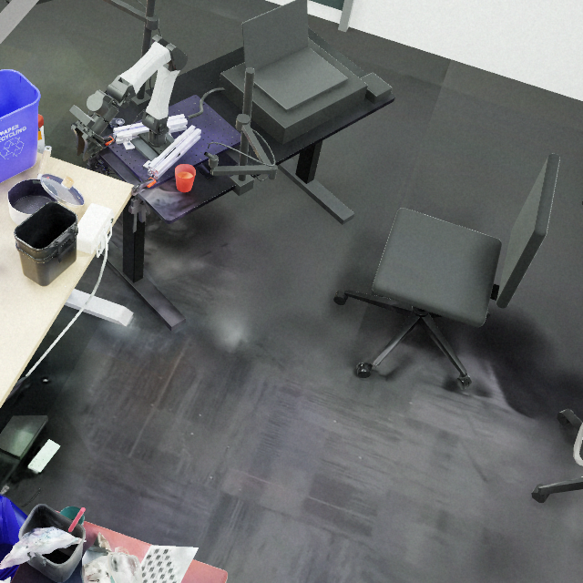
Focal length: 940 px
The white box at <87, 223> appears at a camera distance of 3.1 m.
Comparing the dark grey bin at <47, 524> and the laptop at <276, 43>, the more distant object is the laptop.
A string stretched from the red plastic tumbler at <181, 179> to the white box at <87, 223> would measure 0.4 m.
